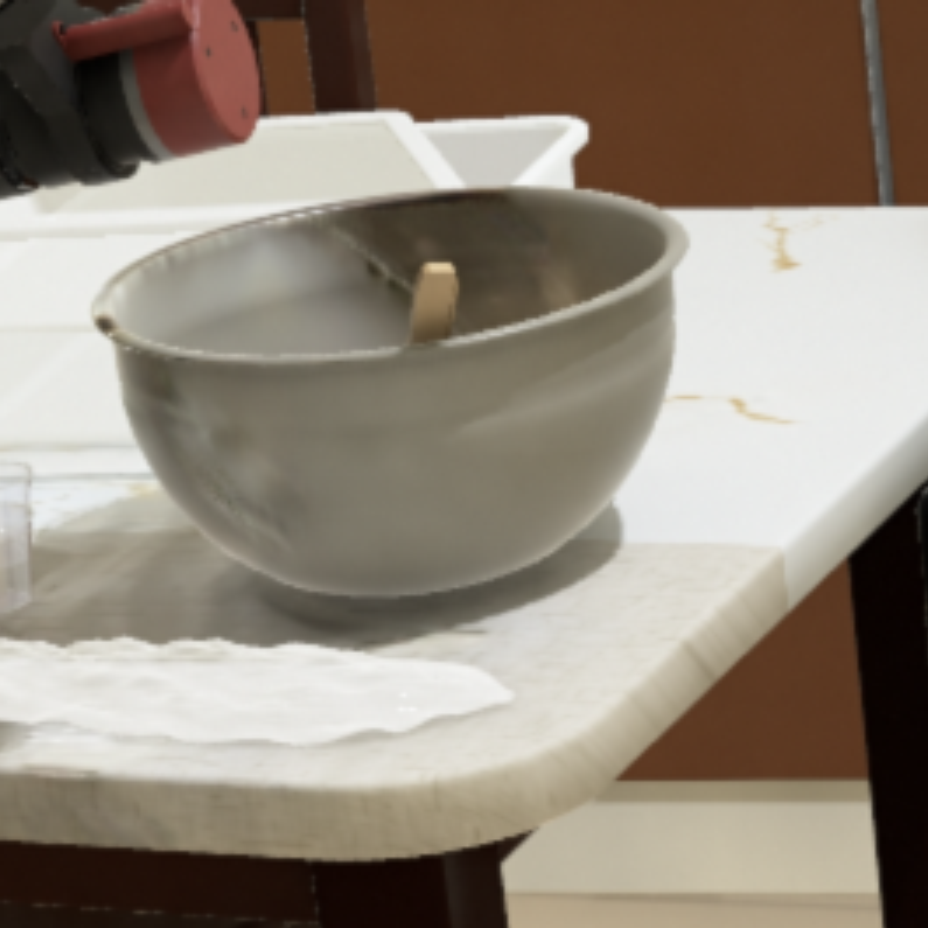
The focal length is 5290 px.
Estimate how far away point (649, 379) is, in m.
2.230
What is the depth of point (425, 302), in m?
2.149
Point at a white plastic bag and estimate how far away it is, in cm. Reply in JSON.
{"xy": [173, 684], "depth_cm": 216.5}
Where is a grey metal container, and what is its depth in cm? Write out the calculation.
Location: (299, 383)
Edges: (130, 428), (672, 360)
Span in pixels = √((672 − 130)² + (428 − 360)²) = 546 px
Actual span ≈ 23.1 cm
Depth = focal length × actual span / span in pixels = 5290 × 23.1 / 546 = 223.8 cm
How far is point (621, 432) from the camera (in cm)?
222.5
